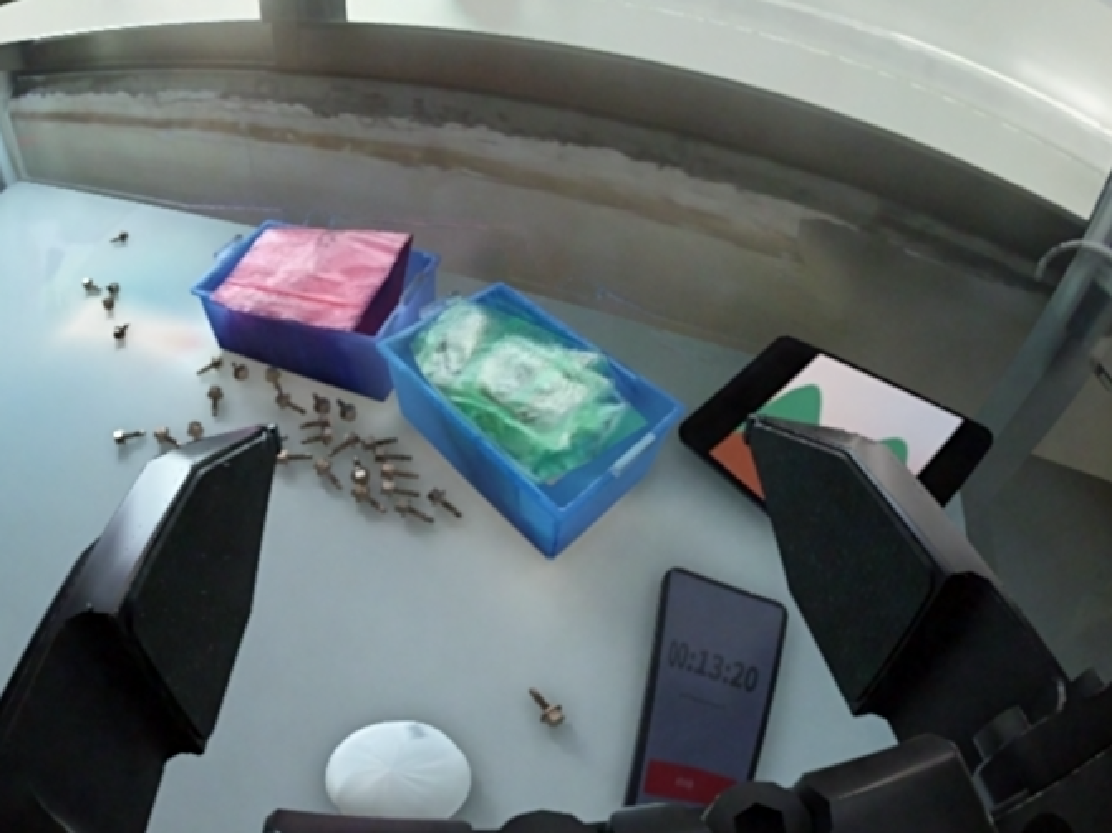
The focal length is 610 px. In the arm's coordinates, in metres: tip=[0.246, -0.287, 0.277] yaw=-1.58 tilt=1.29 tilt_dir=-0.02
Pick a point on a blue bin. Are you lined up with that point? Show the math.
Blue bin: pixel (524, 509)
Spot straight below the gripper: (495, 715)
Error right in the image ≈ 0.017 m
Error up in the image ≈ 0.091 m
Image right, in the arm's axes = (cos(yaw), sin(yaw)) = (cos(-1.58), sin(-1.58)) = (-0.009, -1.000)
Image up, in the arm's axes = (-sin(yaw), cos(yaw)) = (1.000, -0.009)
Move = error right × image right + error up × image up = 0.017 × (-0.009, -1.000) + 0.091 × (1.000, -0.009) = (0.091, -0.018) m
Target = tip + move = (0.246, -0.287) + (0.091, -0.018) = (0.337, -0.305) m
Distance to move = √(0.091² + (-0.018)²) = 0.093 m
Lined up (within 0.02 m)? 0.093 ≥ 0.02, so no
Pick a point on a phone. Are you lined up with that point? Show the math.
Phone: pixel (715, 724)
Spot straight below the gripper: (495, 715)
Error right in the image ≈ 0.094 m
Error up in the image ≈ -0.016 m
Image right, in the arm's axes = (cos(yaw), sin(yaw)) = (cos(-1.58), sin(-1.58)) = (-0.009, -1.000)
Image up, in the arm's axes = (-sin(yaw), cos(yaw)) = (1.000, -0.009)
Move = error right × image right + error up × image up = 0.094 × (-0.009, -1.000) + (-0.016) × (1.000, -0.009) = (-0.017, -0.094) m
Target = tip + move = (0.246, -0.287) + (-0.017, -0.094) = (0.229, -0.381) m
Distance to move = √((-0.017)² + (-0.094)²) = 0.096 m
Lined up (within 0.02 m)? 0.096 ≥ 0.02, so no
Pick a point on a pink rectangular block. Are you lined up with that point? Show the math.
Pink rectangular block: pixel (299, 274)
Spot straight below the gripper: (495, 715)
Error right in the image ≈ -0.111 m
Error up in the image ≈ 0.235 m
Image right, in the arm's axes = (cos(yaw), sin(yaw)) = (cos(-1.58), sin(-1.58)) = (-0.009, -1.000)
Image up, in the arm's axes = (-sin(yaw), cos(yaw)) = (1.000, -0.009)
Move = error right × image right + error up × image up = -0.111 × (-0.009, -1.000) + 0.235 × (1.000, -0.009) = (0.236, 0.109) m
Target = tip + move = (0.246, -0.287) + (0.236, 0.109) = (0.482, -0.178) m
Distance to move = √(0.236² + 0.109²) = 0.260 m
Lined up (within 0.02 m)? 0.260 ≥ 0.02, so no
